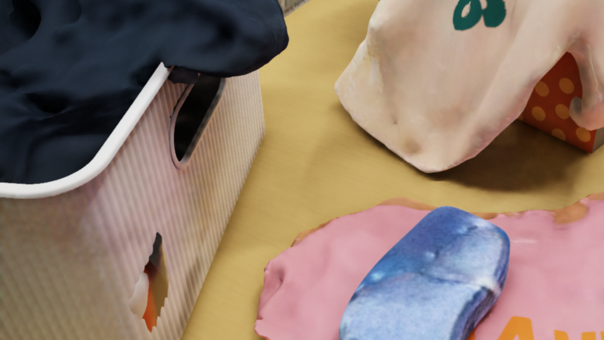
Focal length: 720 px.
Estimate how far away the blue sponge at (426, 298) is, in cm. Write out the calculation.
True span ~ 6.9 cm
Endpoints: (369, 270), (477, 323)
Span in pixels = sqrt((477 - 369)**2 + (323 - 270)**2) = 120 px
Depth = focal length * true span / span in pixels = 720 * 6.9 / 120 = 41.4 cm
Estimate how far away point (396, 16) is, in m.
0.501
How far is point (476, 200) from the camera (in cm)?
53.3
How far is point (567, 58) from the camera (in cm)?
54.3
